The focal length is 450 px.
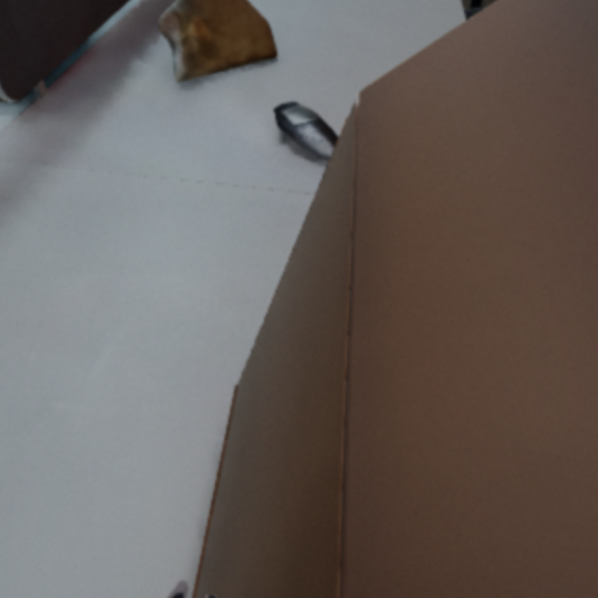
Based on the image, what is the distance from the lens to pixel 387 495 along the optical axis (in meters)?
0.064

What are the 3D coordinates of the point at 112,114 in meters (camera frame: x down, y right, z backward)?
(-0.262, -0.302, -0.731)

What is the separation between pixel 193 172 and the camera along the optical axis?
2.043ft

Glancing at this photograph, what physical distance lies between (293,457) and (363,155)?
9.1 centimetres

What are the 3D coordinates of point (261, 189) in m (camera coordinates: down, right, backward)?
(-0.118, -0.060, -0.605)

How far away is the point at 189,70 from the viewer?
0.819 meters

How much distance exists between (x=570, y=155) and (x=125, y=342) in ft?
1.223

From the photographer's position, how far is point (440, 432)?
68 mm

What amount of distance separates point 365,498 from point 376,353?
2.9 centimetres

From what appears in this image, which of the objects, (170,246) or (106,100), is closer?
(170,246)

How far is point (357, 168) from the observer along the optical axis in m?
0.143

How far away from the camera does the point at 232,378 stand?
0.378 metres

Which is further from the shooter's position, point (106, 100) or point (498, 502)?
point (106, 100)

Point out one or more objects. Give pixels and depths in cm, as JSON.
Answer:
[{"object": "brown paper bag", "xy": [208, 23], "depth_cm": 85.3}]

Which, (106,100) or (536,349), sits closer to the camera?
(536,349)

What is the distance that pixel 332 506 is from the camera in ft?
0.228

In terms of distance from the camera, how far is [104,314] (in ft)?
1.375
